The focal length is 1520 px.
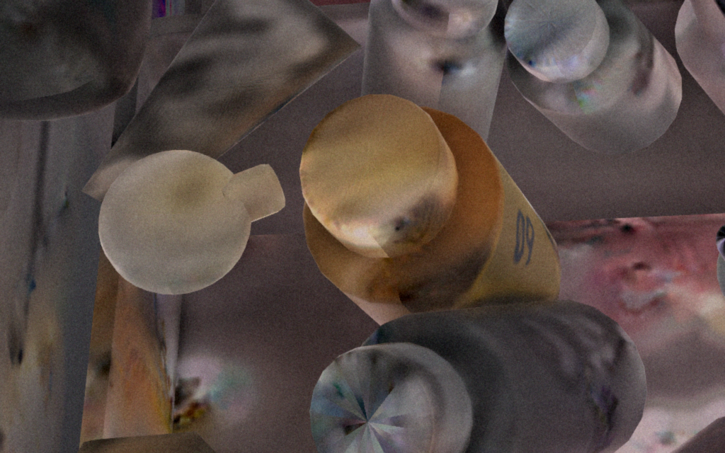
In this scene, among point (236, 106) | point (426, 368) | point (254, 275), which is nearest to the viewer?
point (426, 368)

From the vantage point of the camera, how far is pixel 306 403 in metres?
0.393

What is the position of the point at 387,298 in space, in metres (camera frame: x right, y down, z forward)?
(0.005, 0.014, 0.301)

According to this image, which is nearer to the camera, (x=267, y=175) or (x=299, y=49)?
(x=267, y=175)

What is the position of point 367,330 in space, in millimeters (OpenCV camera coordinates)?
(1, 27, 400)

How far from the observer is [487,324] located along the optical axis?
0.968ft

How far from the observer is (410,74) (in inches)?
13.36

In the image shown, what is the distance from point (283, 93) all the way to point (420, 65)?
3.3 centimetres

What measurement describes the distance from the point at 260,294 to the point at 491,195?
0.393 feet

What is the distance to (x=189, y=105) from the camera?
0.325m

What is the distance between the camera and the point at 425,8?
0.329 meters

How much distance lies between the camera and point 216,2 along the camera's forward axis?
0.339m

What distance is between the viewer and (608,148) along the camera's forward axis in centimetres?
36.5

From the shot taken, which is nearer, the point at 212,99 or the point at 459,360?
the point at 459,360

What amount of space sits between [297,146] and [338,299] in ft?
0.145

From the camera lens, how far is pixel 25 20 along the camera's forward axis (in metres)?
0.266

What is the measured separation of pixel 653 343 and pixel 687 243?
3.0cm
